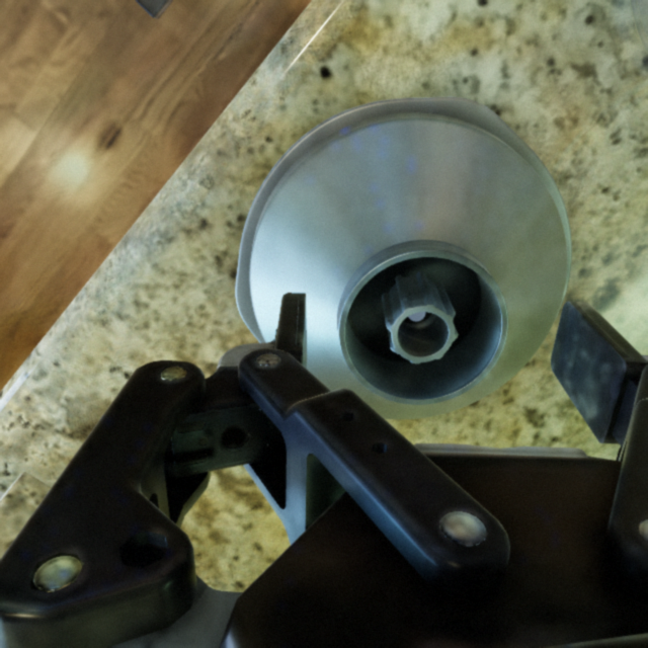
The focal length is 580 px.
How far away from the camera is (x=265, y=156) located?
251 mm

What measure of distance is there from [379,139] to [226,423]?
12.8cm

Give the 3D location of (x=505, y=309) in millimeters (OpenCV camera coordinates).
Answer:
(58, -5, 186)

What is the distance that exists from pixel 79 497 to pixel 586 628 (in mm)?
67

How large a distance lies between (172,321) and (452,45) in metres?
0.174

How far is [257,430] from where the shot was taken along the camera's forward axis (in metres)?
0.118

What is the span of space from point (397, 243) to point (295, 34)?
0.356ft

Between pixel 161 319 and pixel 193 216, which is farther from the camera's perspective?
pixel 161 319

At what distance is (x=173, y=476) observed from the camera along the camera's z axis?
4.61 inches

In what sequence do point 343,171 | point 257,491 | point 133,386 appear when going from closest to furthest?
point 133,386
point 343,171
point 257,491

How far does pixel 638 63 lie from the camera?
23.4 centimetres

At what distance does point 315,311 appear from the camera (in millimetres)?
207

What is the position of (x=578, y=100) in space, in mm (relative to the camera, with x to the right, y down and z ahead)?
(105, -92, 240)

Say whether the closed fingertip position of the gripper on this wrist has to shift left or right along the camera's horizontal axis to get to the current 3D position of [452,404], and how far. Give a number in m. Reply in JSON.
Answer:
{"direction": "right", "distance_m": 0.023}

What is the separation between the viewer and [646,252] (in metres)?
0.266

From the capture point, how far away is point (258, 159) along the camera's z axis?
9.89 inches

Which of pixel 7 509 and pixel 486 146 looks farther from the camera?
pixel 7 509

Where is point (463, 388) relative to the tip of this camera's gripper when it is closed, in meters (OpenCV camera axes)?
(0.017, 0.024, 0.026)

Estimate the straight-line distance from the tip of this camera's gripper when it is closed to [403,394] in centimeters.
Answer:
4.0

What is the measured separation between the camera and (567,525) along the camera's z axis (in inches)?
3.24

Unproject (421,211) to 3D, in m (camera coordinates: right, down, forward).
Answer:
(0.032, -0.037, 0.192)

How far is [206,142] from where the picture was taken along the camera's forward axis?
25.4 cm

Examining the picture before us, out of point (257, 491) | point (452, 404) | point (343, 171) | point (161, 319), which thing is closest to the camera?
point (343, 171)

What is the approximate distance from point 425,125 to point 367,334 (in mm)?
78

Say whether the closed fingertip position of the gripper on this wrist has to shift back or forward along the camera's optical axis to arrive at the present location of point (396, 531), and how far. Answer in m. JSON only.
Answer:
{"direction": "back", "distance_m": 0.096}

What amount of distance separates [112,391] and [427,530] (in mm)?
258
